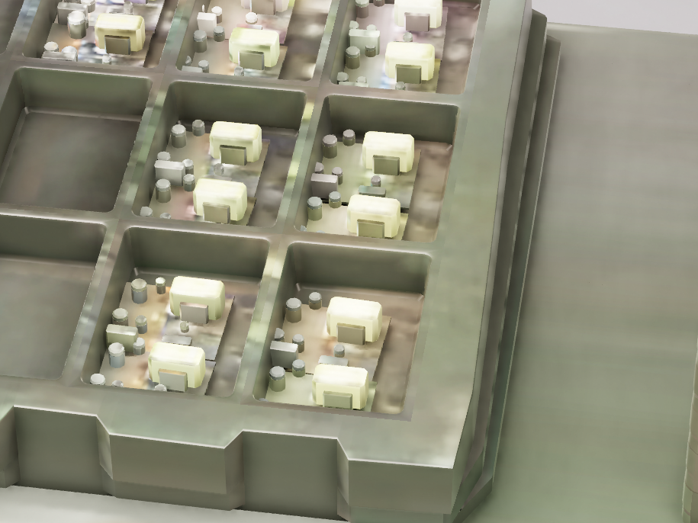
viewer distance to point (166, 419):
122 cm.
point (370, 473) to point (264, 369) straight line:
7 cm.
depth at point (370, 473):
121 cm.
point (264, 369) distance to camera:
125 cm.
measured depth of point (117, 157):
137 cm.
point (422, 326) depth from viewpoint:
126 cm.
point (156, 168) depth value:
135 cm.
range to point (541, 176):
140 cm.
